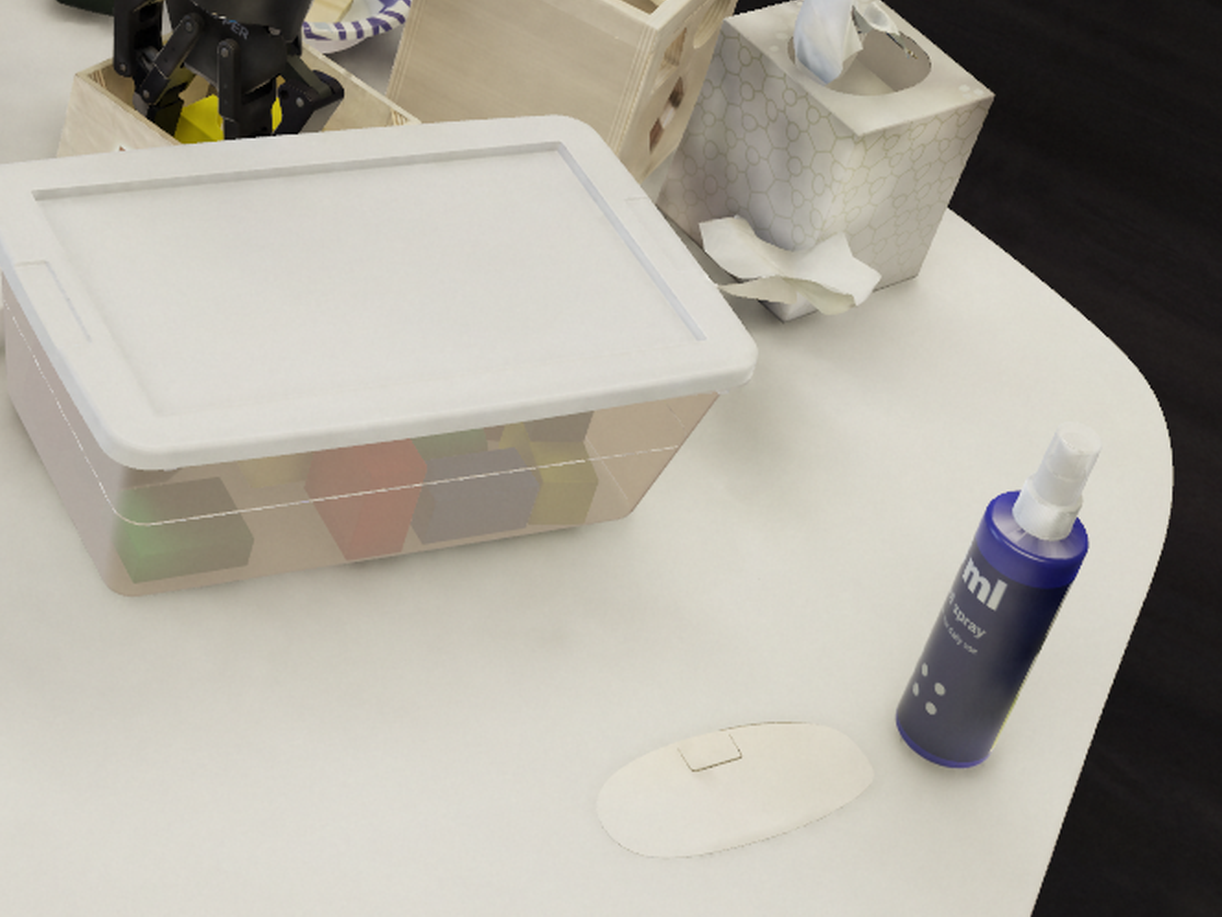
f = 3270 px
- more distant of the tissue at 821,8 / the blue spray bottle at 985,638: The tissue.
- gripper opening for the blue spray bottle at 985,638: 0.05 meters.
- depth reading for the crumpled white paper at 729,249: 1.74 meters.
